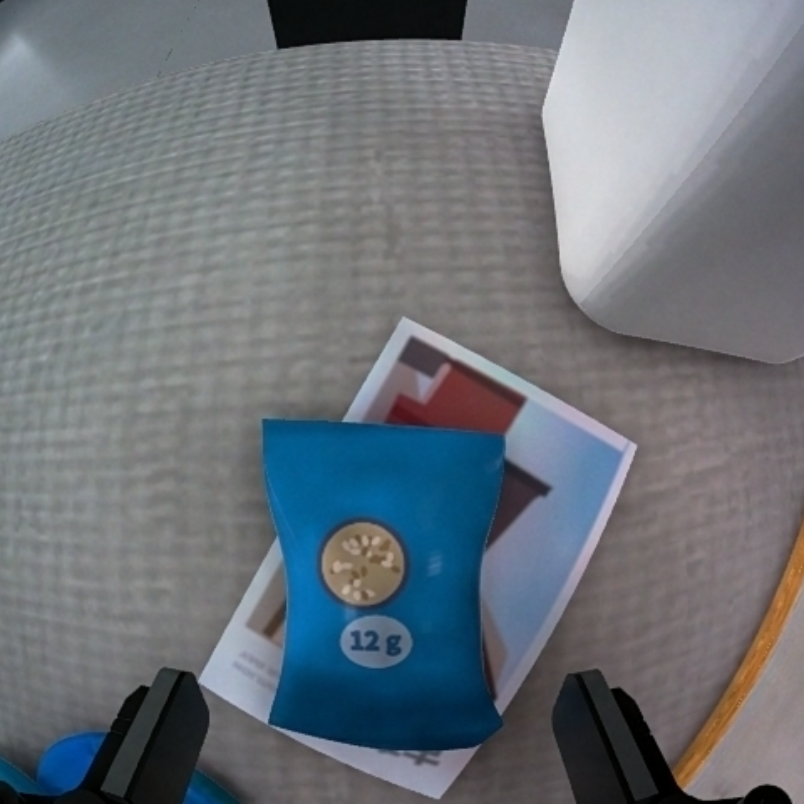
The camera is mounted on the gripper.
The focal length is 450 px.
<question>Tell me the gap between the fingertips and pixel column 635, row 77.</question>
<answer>16.1 cm.</answer>
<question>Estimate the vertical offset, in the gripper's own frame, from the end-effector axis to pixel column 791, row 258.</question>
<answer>Up 10.4 cm.</answer>
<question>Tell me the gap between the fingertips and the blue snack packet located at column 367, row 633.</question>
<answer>1.5 cm.</answer>
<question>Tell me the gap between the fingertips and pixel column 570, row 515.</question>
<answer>8.1 cm.</answer>
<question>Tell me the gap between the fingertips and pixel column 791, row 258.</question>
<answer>14.6 cm.</answer>
